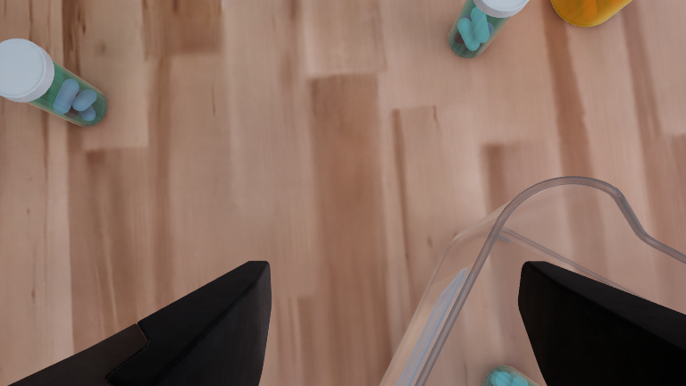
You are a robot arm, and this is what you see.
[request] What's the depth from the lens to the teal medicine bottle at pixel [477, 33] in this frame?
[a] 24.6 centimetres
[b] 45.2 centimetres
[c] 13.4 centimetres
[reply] [a] 24.6 centimetres
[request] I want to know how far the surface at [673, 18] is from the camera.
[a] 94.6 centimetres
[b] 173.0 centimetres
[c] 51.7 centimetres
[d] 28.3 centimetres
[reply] [d] 28.3 centimetres
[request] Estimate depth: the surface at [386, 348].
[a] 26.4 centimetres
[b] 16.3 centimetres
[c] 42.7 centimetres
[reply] [a] 26.4 centimetres
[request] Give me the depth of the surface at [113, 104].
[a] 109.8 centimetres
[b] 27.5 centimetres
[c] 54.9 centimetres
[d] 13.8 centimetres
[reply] [b] 27.5 centimetres
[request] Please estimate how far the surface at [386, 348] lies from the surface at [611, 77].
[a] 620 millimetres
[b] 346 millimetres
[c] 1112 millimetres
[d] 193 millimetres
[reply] [d] 193 millimetres
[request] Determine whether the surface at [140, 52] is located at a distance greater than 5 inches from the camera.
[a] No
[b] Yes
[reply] [b] Yes
